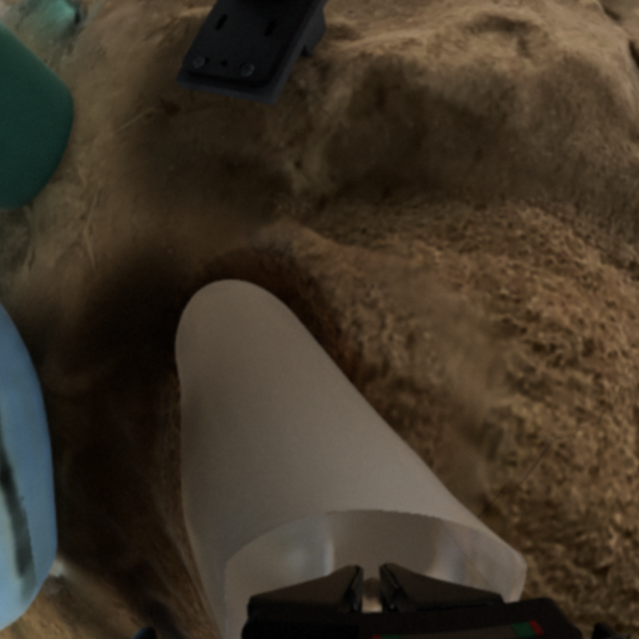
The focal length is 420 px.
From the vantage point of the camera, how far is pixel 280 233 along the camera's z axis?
346 mm

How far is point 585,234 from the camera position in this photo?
0.950ft

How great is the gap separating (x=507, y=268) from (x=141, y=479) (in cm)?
38.7

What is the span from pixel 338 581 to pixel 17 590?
0.447 metres

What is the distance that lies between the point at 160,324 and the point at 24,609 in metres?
0.386

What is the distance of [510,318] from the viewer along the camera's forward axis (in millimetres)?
259

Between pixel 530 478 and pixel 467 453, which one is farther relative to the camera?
pixel 467 453

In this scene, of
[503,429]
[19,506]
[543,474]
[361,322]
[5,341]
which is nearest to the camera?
[543,474]

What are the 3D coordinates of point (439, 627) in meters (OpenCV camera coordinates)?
(0.022, 0.062, 0.066)

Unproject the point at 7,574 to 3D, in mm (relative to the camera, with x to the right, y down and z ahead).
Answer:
(-329, 256, 293)

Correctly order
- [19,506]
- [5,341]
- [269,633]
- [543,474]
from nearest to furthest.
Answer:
[269,633] → [543,474] → [19,506] → [5,341]

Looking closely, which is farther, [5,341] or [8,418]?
[5,341]

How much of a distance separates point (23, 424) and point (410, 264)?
1.370ft

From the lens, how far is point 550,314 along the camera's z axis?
0.824 ft

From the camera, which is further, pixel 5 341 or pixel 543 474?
pixel 5 341

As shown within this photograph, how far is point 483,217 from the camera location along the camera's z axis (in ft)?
1.018

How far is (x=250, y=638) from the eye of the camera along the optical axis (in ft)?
0.235

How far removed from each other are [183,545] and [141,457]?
0.350 feet

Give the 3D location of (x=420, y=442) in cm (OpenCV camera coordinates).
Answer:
(5.9, 7.4, 23.7)

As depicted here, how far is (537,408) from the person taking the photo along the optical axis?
0.223m

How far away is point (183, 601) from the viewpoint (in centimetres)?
35.4

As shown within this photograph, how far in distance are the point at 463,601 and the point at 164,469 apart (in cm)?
32.5

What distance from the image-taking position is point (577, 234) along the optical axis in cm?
28.9
